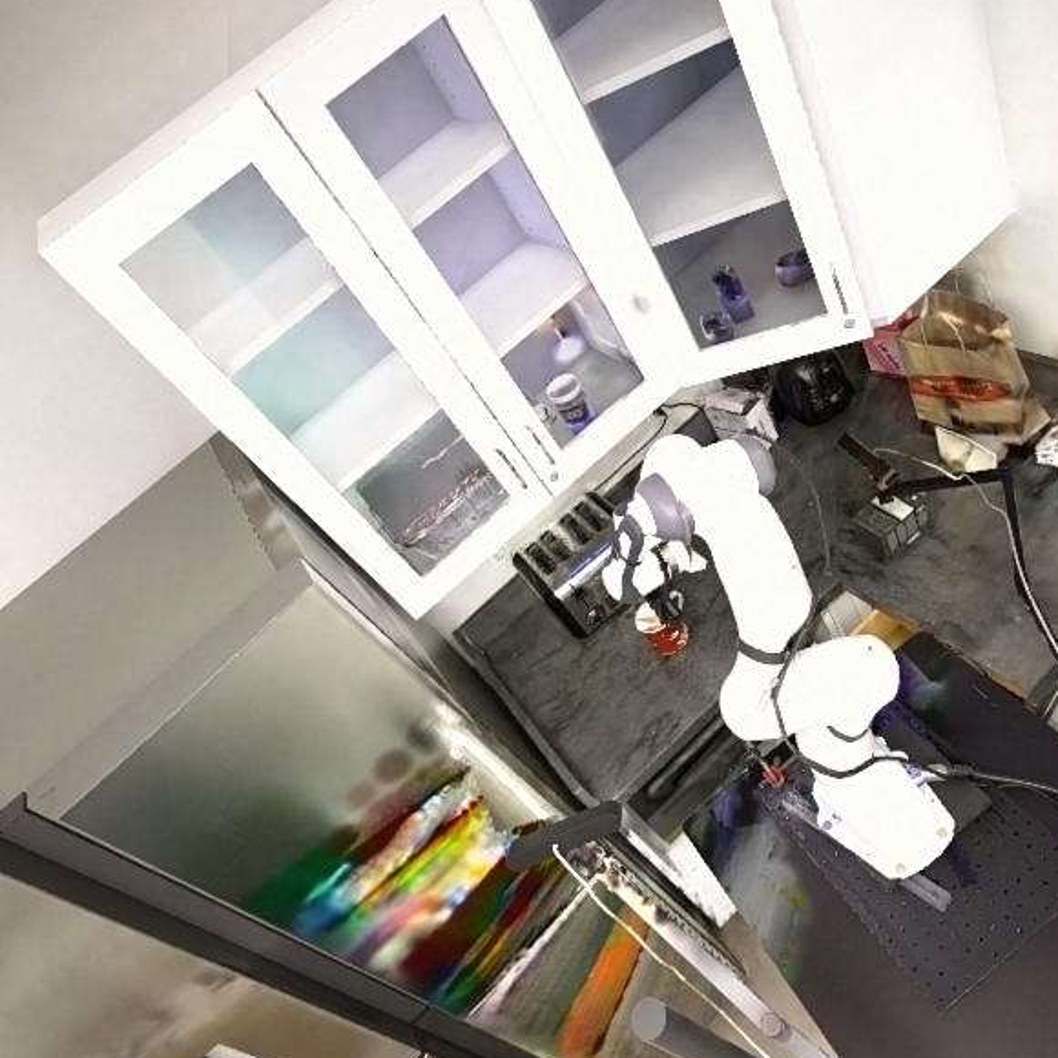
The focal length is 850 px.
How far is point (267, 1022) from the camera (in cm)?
132.7
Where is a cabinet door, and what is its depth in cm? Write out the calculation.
Pixel: (684, 26)
Endpoints: (571, 169), (800, 97)
Size in the image = √((800 - 571)² + (169 - 97)²) = 240 px
Actual size ≈ 38.5 cm
Distance from the camera = focal length × actual size / size in the image = 850 × 38.5 / 240 = 136.4 cm
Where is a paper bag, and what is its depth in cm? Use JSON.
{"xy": [985, 380], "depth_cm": 171.4}
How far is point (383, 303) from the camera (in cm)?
138.7
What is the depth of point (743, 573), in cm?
114.7
